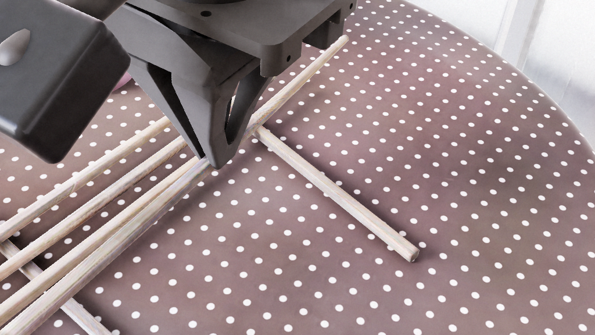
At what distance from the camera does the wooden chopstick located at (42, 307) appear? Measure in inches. The camera depth at the wooden chopstick located at (42, 307) is 10 inches.
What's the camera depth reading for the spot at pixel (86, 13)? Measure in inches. Judging by eye, the spot at pixel (86, 13) is 8 inches from the camera.
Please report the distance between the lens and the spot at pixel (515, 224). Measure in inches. The spot at pixel (515, 224) has a depth from the camera of 14 inches.
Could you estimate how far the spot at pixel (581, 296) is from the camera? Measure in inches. The spot at pixel (581, 296) appears at a camera distance of 13 inches.
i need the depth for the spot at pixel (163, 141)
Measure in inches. Looking through the camera, the spot at pixel (163, 141) is about 16 inches away.
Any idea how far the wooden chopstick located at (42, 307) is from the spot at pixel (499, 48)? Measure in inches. The segment joining the wooden chopstick located at (42, 307) and the spot at pixel (499, 48) has a length of 21 inches.
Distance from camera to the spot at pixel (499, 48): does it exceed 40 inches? Nope.
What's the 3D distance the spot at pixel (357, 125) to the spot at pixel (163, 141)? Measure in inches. Between the spot at pixel (357, 125) and the spot at pixel (163, 141), the distance is 5 inches.
